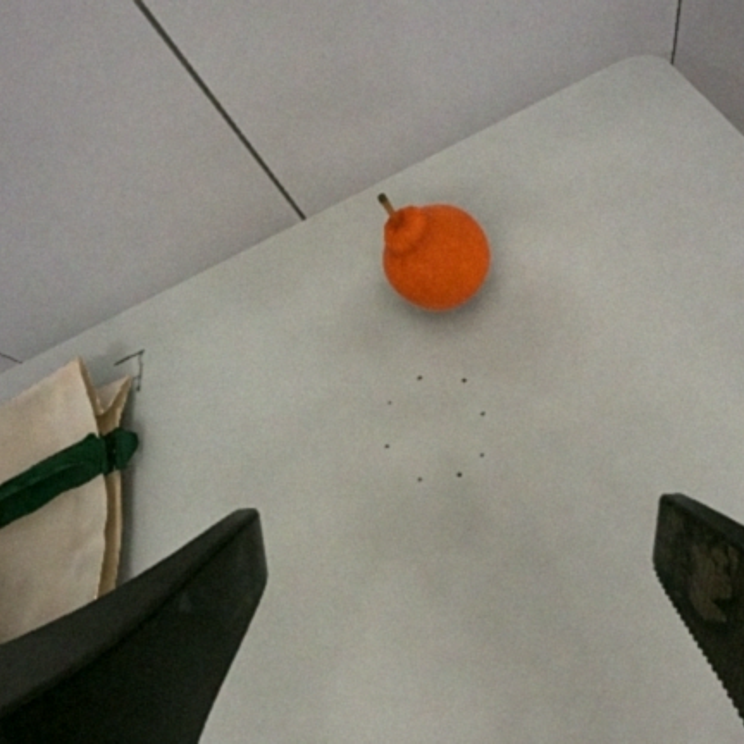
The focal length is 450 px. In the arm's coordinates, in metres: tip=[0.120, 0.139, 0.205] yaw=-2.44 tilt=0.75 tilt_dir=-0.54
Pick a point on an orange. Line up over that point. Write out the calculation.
Orange: pixel (422, 272)
Where the gripper would land: (535, 553)
Error right in the image ≈ -0.050 m
Error up in the image ≈ 0.182 m
Image right, in the arm's axes = (cos(yaw), sin(yaw)) = (cos(-2.44), sin(-2.44)) = (-0.764, -0.645)
Image up, in the arm's axes = (-sin(yaw), cos(yaw)) = (0.645, -0.764)
Move = error right × image right + error up × image up = -0.050 × (-0.764, -0.645) + 0.182 × (0.645, -0.764) = (0.156, -0.107) m
Goal = tip + move = (0.120, 0.139) + (0.156, -0.107) = (0.276, 0.032) m
Length of the move = √(0.156² + (-0.107)²) = 0.189 m
Already lined up (within 0.02 m)? 0.189 ≥ 0.02, so no
